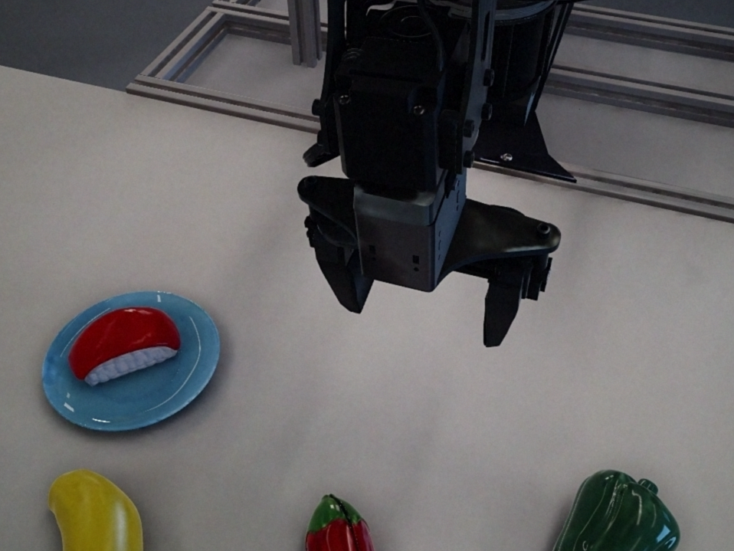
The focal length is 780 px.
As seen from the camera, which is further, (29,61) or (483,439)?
(29,61)

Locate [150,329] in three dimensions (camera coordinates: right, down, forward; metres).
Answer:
(-0.114, 0.028, 0.412)

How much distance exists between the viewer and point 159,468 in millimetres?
387

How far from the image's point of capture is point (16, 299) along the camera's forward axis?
0.47 meters

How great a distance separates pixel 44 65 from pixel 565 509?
1.99 meters

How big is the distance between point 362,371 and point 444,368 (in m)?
0.04

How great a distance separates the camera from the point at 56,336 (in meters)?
0.45

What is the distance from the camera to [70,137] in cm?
57.4

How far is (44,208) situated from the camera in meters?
0.52

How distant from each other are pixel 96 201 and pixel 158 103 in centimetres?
11.5

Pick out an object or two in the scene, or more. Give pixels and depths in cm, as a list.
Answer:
- yellow banana (111, 521): 33.6 cm
- green bell pepper (598, 513): 32.7 cm

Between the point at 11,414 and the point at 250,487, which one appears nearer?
the point at 250,487

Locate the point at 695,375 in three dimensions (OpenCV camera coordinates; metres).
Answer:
(0.178, 0.055, 0.421)

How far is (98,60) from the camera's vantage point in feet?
6.62

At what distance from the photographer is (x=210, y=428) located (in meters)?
0.40

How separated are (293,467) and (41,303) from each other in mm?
190

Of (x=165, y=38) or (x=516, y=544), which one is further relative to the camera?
(x=165, y=38)

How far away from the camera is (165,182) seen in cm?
53.8
